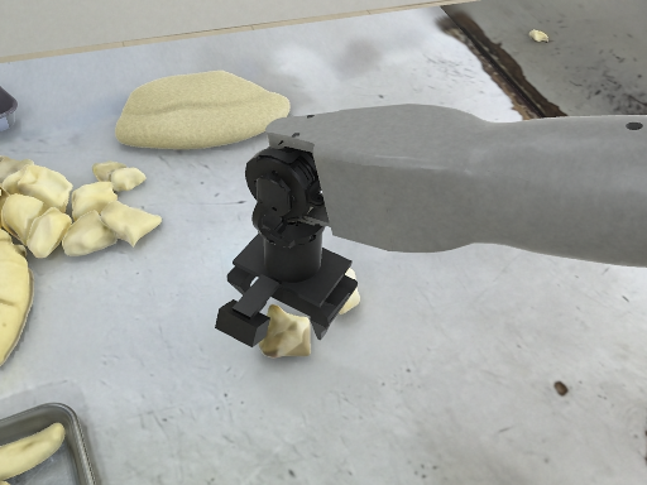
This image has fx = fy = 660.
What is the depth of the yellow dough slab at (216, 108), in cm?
101.9
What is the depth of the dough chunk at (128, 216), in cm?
88.5
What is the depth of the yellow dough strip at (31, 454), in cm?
66.0
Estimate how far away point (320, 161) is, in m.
0.510
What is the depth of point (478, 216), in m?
0.475
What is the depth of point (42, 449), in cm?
61.8
